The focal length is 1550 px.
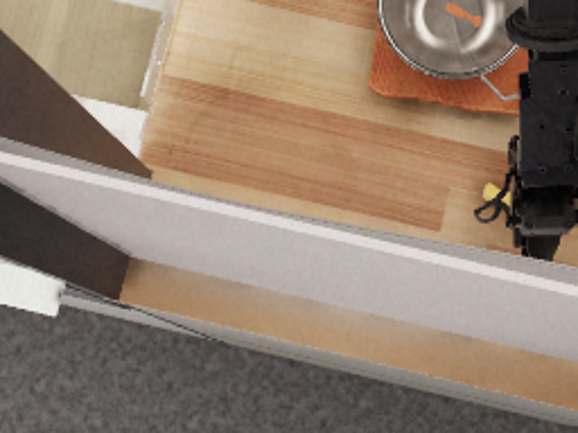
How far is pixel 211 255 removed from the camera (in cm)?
81.5

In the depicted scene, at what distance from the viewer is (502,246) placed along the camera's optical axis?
98.0 centimetres

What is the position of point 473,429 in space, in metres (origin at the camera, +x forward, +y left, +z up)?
(1.558, -0.184, -0.213)

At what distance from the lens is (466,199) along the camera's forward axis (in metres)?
0.98

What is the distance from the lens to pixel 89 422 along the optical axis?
158.9 centimetres

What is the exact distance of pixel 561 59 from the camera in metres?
0.77

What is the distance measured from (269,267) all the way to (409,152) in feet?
0.74

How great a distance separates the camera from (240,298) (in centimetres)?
98.9

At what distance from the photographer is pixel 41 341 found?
1.60 meters

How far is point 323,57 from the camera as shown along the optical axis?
1004mm

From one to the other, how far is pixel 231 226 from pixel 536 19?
22.3 centimetres

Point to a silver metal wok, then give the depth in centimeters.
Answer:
(439, 37), 98.8 centimeters

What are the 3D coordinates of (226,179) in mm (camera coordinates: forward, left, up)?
(999, 40, 24)
